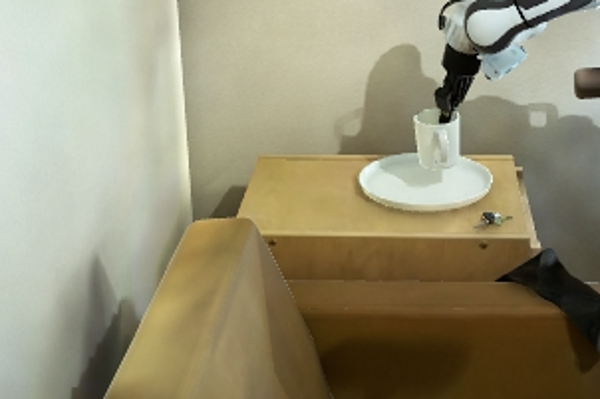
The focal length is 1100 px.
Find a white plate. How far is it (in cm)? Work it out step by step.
Position in the image: (451, 187)
Edge pixels: (360, 181), (492, 181)
Span in pixels = 492 - 360 = 132 px
Actual span: about 26.3 cm
Depth = focal length * actual span / span in pixels = 1100 * 26.3 / 132 = 219.2 cm
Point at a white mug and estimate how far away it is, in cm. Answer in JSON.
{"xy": [444, 137], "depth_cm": 207.8}
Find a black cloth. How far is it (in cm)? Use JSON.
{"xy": [577, 302], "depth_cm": 179.3}
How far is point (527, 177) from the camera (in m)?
2.46
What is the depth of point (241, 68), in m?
2.45
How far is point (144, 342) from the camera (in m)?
1.45
